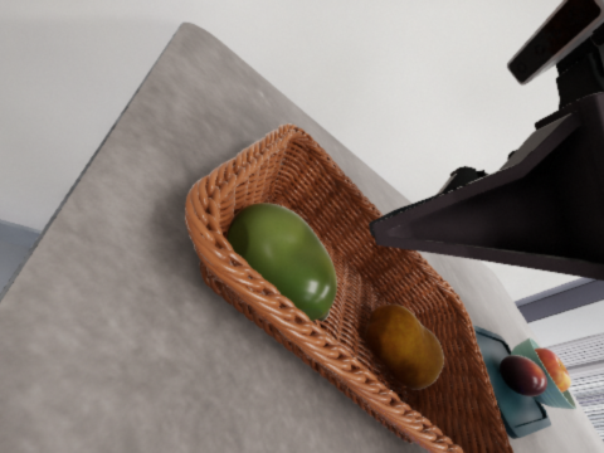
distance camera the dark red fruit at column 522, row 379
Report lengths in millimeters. 428 mm.
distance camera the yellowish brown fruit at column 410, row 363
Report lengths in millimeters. 210 mm.
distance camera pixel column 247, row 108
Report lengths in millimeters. 352 mm.
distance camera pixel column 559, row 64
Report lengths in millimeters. 149 mm.
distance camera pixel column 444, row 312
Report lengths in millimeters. 310 mm.
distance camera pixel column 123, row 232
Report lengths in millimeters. 155 mm.
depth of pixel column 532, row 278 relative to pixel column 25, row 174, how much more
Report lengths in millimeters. 720 mm.
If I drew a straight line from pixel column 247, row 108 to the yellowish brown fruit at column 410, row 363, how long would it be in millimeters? 340 mm.
